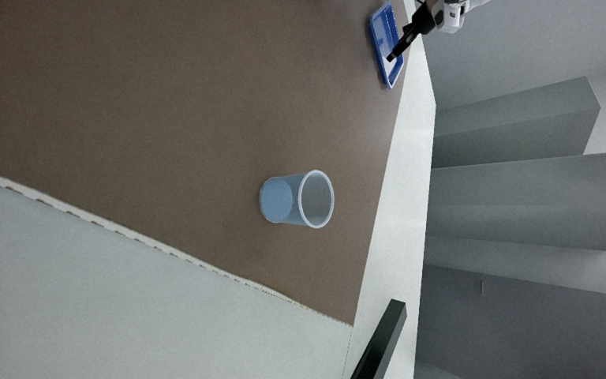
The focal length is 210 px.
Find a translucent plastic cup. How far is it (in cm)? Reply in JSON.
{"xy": [313, 191], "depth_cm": 38.3}
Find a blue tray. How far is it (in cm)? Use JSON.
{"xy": [379, 24], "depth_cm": 84.4}
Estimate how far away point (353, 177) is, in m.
0.629
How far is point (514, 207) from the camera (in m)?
1.673
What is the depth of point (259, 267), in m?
0.354
